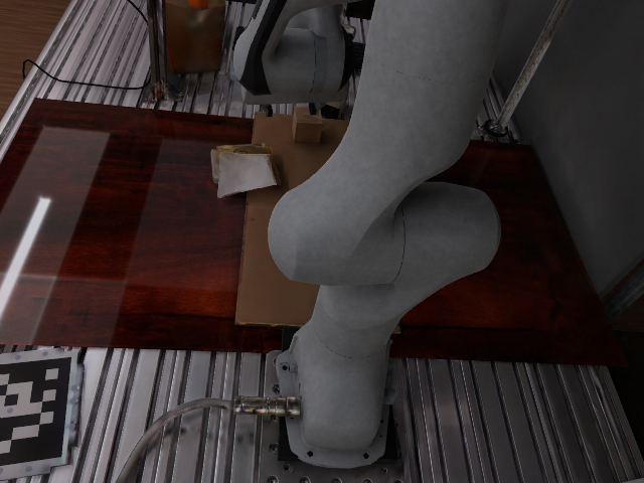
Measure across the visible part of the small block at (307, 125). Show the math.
Actual size ≈ 6.7 cm
Endpoints: (293, 125), (323, 125)
Apparent size = 323 − 293 = 30 px
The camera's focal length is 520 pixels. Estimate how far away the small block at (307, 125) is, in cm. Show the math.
Distance = focal length × actual size ÷ apparent size = 520 × 6.7 ÷ 30 = 116.1 cm
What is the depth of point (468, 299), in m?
0.991
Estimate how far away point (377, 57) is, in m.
0.422
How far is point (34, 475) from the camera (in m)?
0.698
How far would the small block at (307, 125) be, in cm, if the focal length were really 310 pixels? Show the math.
Distance = focal length × actual size ÷ apparent size = 310 × 6.7 ÷ 30 = 69.2 cm
